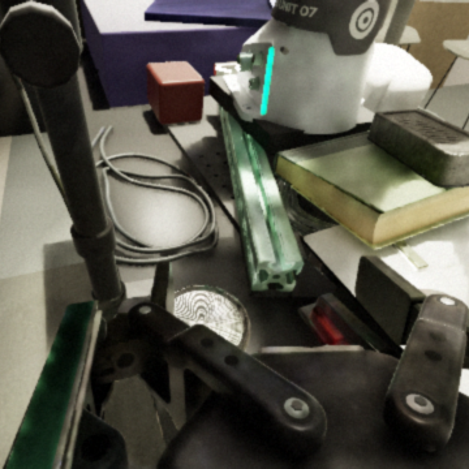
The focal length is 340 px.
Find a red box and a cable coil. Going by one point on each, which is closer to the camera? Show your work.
Red box: pixel (177, 82), depth ≈ 50.2 cm
Cable coil: pixel (145, 250), depth ≈ 33.6 cm
Comparison: 33.6 < 50.2
Answer: cable coil
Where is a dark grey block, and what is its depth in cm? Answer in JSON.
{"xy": [448, 150], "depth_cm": 27.1}
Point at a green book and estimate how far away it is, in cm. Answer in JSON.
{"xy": [357, 193], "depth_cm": 28.0}
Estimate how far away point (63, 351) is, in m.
0.09
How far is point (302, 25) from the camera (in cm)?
35.5
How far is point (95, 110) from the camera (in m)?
0.60
